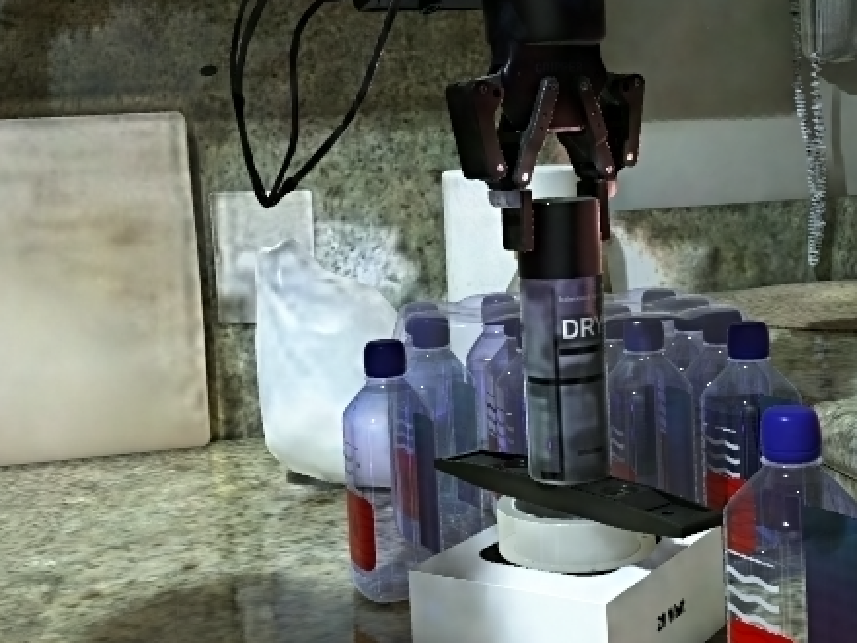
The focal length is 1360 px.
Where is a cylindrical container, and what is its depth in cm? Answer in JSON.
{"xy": [550, 392], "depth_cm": 82.2}
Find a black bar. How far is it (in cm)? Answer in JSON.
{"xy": [491, 464], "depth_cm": 88.8}
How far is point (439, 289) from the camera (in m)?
1.533
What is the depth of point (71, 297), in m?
1.431
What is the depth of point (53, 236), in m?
1.425
